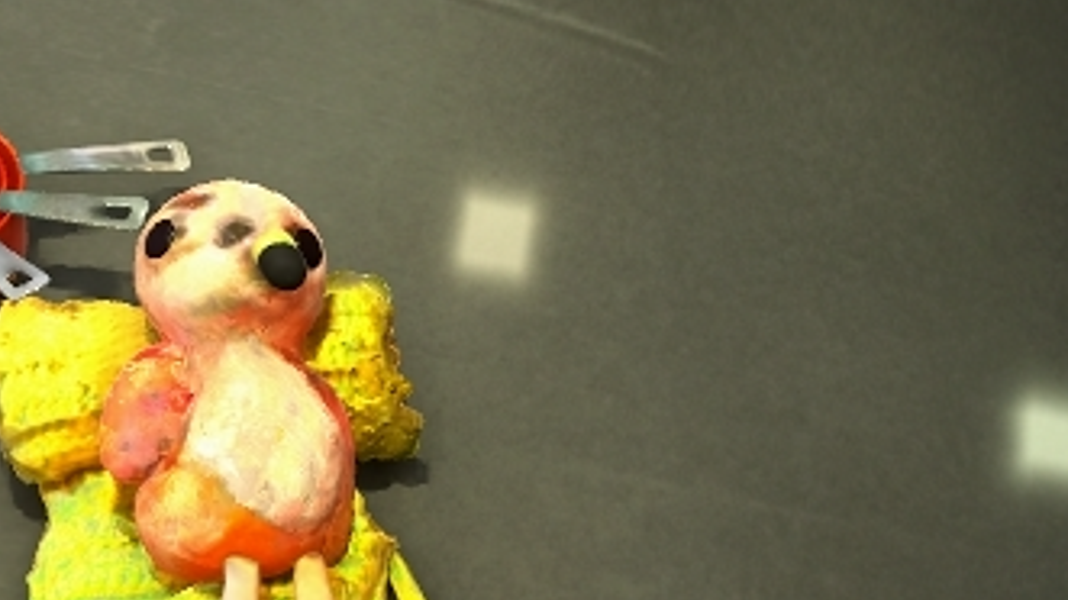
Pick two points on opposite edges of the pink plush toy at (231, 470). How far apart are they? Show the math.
Actual size ≈ 8.8 cm
Endpoints: (139, 485), (354, 452)
Apparent size = √((354 - 139)² + (485 - 452)²) = 218 px
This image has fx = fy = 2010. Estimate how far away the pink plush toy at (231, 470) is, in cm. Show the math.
Depth = focal length × actual size / apparent size = 2010 × 8.8 / 218 = 81.1 cm
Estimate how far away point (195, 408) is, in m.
0.808
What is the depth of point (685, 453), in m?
0.914
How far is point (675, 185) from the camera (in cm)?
101.8
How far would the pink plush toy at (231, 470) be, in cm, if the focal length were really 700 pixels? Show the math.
Depth = focal length × actual size / apparent size = 700 × 8.8 / 218 = 28.3 cm
